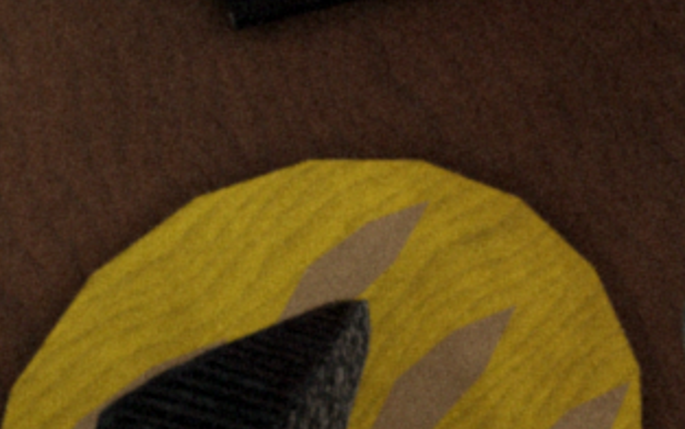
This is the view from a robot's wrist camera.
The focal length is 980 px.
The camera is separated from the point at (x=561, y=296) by 0.235 m.
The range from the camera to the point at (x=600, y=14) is 0.276 m.
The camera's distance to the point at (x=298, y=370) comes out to 0.153 m.
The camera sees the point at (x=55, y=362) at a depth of 0.228 m.
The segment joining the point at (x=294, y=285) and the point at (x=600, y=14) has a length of 0.120 m.
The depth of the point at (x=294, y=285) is 0.236 m.
